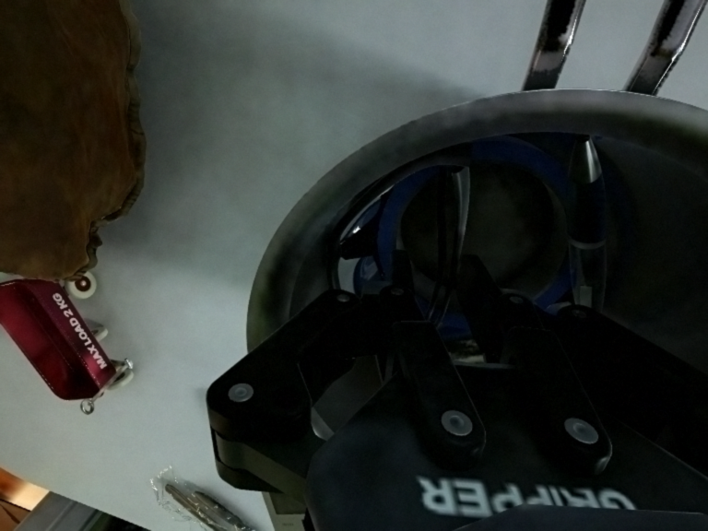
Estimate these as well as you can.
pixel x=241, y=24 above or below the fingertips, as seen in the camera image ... Above
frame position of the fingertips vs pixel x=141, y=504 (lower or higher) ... Higher
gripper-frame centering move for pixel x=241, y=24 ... Left by 3.7 inches, then up by 4.0 inches
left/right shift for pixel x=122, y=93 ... Left by 5.5 inches
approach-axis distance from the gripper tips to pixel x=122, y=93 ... 0.9 inches
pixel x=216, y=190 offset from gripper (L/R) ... Left by 4.9 inches
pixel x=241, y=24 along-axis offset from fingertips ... 2.6 inches
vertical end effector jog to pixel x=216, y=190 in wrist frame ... Up by 0.7 inches
